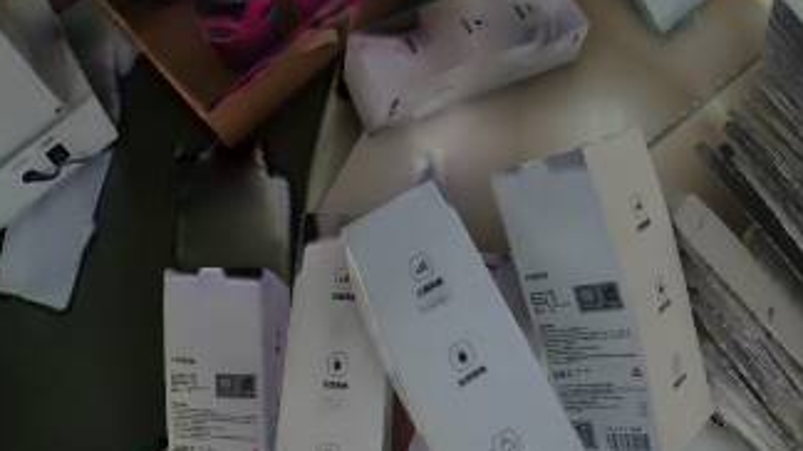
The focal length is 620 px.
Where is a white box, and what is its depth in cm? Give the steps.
Position in the image: (430, 343)
Edges: (406, 408), (530, 347)
Apparent size = √((530 − 406)² + (408 − 347)²) = 138 px
Physical size ≈ 6.0 cm
Depth = focal length × physical size ÷ apparent size = 620 × 6.0 ÷ 138 = 27.0 cm
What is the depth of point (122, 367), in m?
0.398
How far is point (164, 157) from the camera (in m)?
0.458
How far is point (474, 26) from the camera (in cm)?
43.8
